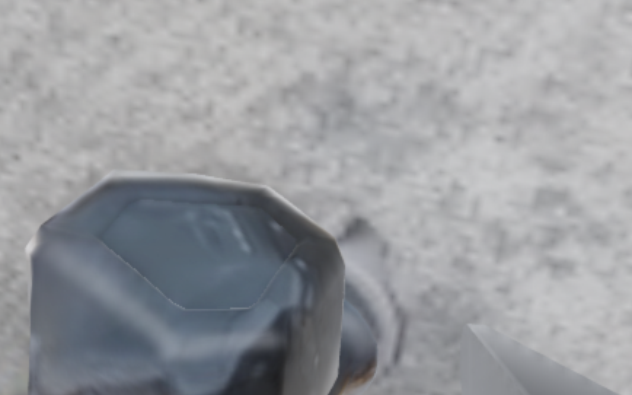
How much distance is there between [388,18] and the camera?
0.419 feet

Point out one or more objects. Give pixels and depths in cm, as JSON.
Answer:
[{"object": "dark grey tap handle", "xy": [204, 341], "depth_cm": 7.4}]

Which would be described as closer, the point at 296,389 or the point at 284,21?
the point at 296,389

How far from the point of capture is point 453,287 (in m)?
0.142

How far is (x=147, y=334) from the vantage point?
74 mm

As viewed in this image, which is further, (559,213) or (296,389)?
(559,213)

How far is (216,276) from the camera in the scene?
0.081 meters

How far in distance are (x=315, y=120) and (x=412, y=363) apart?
0.044 m

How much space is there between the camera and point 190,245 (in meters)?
0.084

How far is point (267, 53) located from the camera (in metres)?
0.133

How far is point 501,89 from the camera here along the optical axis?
129 mm

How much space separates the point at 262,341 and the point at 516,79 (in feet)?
0.223

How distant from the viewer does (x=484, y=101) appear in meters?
0.130

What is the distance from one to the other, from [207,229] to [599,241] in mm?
71

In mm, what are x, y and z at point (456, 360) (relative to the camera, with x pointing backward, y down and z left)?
(-148, 26, -23)

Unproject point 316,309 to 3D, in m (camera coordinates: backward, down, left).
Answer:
(-0.084, 0.010, 0.000)
